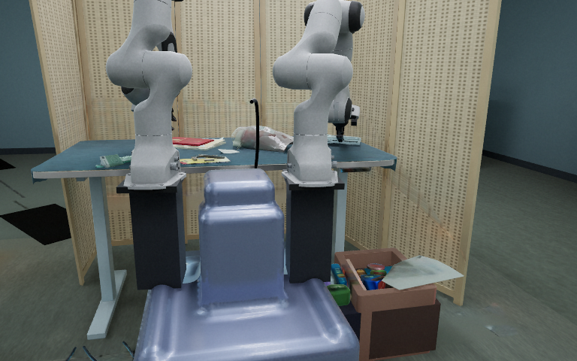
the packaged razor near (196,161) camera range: 5.3 ft
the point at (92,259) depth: 7.8 ft
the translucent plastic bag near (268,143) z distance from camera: 6.1 ft
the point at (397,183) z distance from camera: 7.3 ft
